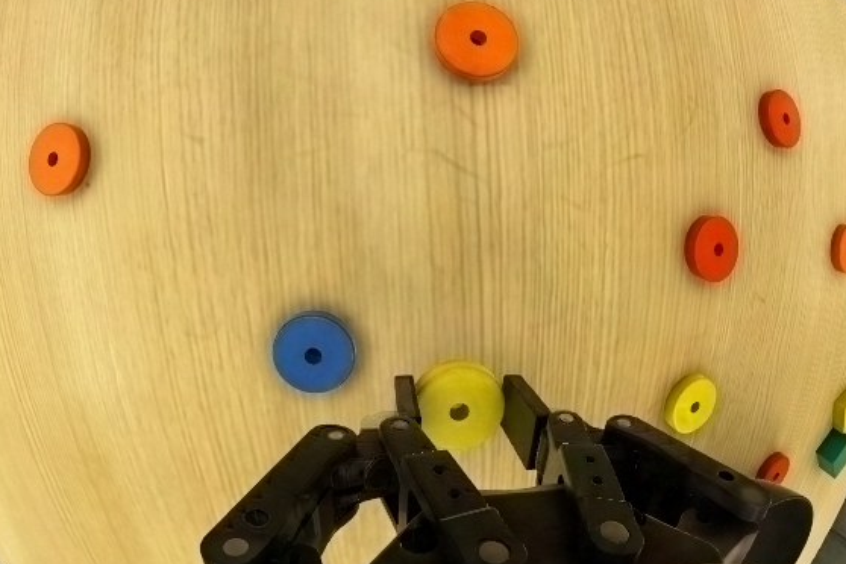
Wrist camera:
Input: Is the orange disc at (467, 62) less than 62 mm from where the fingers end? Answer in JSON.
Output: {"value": false}
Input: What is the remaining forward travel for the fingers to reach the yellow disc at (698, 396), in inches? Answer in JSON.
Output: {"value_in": 1}
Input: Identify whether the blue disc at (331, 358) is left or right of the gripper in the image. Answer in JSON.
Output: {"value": "left"}
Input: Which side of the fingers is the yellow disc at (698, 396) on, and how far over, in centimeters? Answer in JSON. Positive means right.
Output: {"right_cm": 15}
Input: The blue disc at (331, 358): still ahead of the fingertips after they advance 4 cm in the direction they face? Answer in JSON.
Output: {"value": false}
